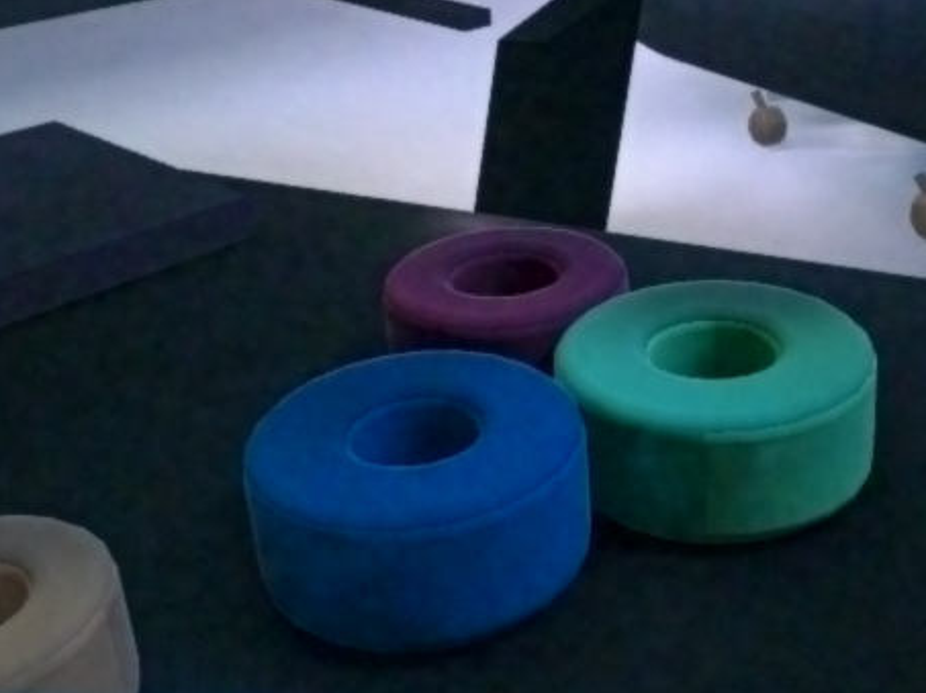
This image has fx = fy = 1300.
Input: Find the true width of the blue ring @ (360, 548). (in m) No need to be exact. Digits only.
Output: 0.03
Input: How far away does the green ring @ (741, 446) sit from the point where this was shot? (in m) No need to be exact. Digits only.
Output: 0.13
